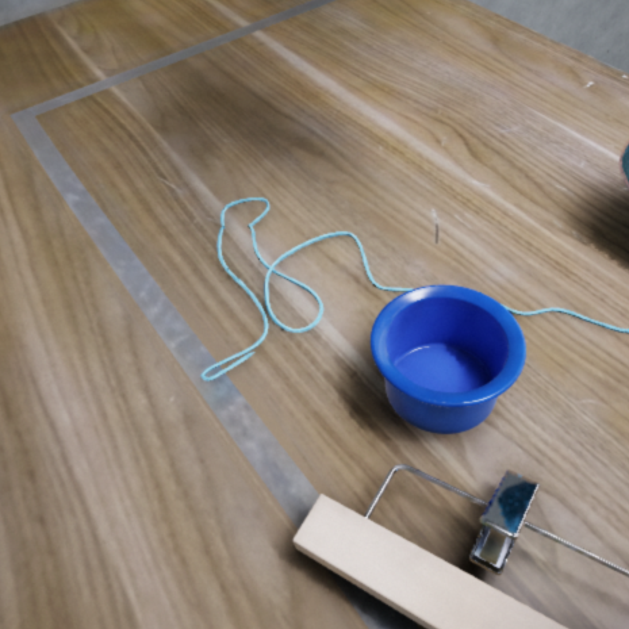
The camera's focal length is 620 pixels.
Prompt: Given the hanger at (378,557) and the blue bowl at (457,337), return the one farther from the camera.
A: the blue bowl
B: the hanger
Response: A

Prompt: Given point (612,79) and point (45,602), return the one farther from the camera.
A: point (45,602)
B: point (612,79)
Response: B

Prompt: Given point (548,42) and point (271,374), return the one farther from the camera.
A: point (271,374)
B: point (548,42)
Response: B

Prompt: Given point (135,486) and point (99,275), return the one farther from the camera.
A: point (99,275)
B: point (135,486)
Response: A

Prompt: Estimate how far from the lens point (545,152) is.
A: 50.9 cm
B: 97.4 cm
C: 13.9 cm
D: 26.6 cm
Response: A

